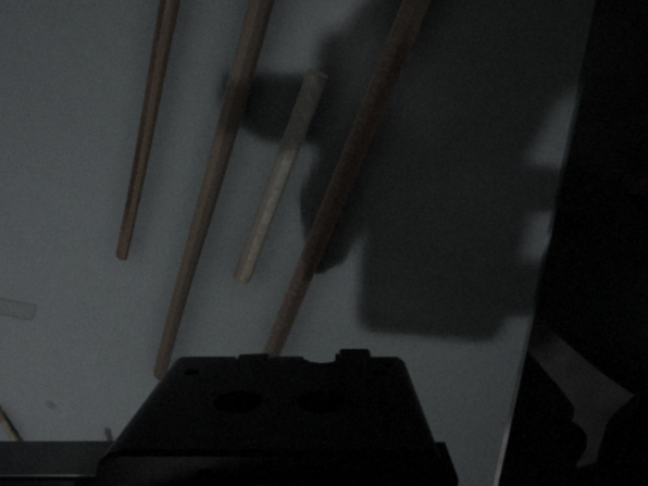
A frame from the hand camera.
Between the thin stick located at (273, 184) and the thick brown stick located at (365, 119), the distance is 3.7 centimetres.
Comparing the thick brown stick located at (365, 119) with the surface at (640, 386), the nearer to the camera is the thick brown stick located at (365, 119).
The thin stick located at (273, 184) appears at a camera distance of 16.9 centimetres.
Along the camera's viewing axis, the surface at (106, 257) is 20.1 centimetres out.
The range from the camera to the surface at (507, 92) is 15.1 centimetres.
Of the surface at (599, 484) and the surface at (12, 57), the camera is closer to the surface at (12, 57).
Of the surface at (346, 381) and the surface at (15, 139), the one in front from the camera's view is the surface at (346, 381).
